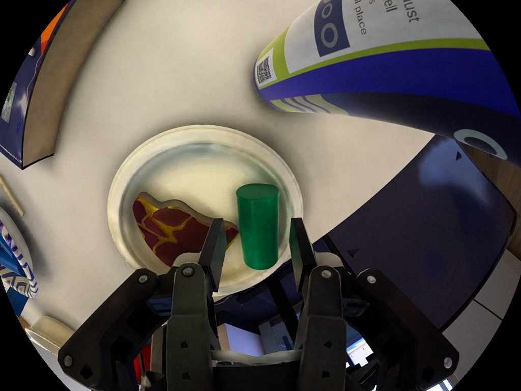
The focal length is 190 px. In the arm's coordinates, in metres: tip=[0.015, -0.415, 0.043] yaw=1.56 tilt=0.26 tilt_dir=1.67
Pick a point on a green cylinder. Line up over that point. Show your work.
Green cylinder: at (265, 206)
Spot straight below the gripper: (255, 223)
Gap right in the image: about 0.007 m
Gap up in the image: about 0.011 m
Image right, in the arm's axes = (cos(yaw), sin(yaw)) = (cos(1.56), sin(1.56)) = (0.011, 1.000)
Image up, in the arm's axes = (-sin(yaw), cos(yaw)) = (-1.000, 0.011)
Move = gap right * image right + gap up * image up = 0.007 * (0.011, 1.000) + 0.011 * (-1.000, 0.011) = (-0.011, 0.007) m
New position = tip + move = (0.015, -0.415) + (-0.011, 0.007) = (0.004, -0.408) m
Distance to move = sqrt((-0.011)^2 + 0.007^2) = 0.013 m
Already lined up (within 0.02 m)? 0.013 < 0.02, so yes
